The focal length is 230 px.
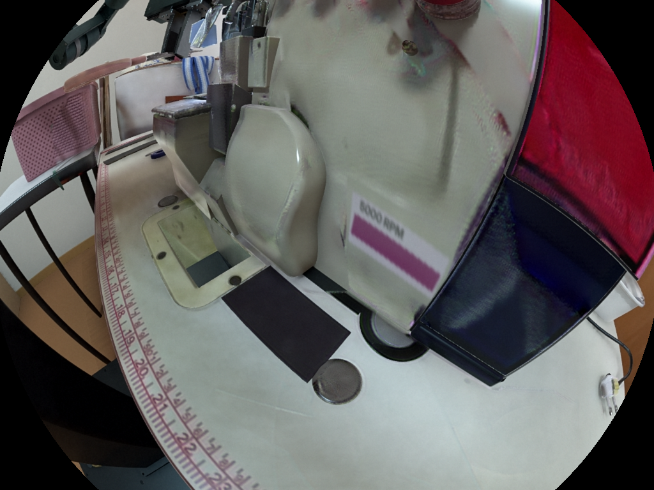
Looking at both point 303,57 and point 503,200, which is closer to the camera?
point 503,200

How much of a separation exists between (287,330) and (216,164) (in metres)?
0.14

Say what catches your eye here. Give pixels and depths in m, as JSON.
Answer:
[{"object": "pink basket", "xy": [87, 140], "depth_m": 0.311}, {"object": "round metal disc", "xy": [342, 386], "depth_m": 0.102}]

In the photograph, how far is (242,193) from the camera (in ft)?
0.43

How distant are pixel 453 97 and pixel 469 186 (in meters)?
0.03

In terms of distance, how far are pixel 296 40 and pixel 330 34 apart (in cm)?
2.4

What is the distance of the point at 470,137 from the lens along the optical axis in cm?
6.5

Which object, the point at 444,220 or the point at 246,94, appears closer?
the point at 444,220

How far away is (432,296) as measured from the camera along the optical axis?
0.349 feet

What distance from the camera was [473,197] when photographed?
0.07m

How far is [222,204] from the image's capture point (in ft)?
0.51

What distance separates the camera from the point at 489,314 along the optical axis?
8.6 cm

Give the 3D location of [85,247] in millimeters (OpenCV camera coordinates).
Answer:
(-1742, 21, 1013)

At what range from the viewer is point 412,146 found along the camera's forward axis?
81 mm

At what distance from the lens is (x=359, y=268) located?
0.13 metres

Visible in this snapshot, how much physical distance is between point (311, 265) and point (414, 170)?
9.7 cm

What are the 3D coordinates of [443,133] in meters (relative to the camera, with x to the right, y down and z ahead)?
(0.043, -0.041, 0.070)

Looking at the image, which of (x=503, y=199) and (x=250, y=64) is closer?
(x=503, y=199)
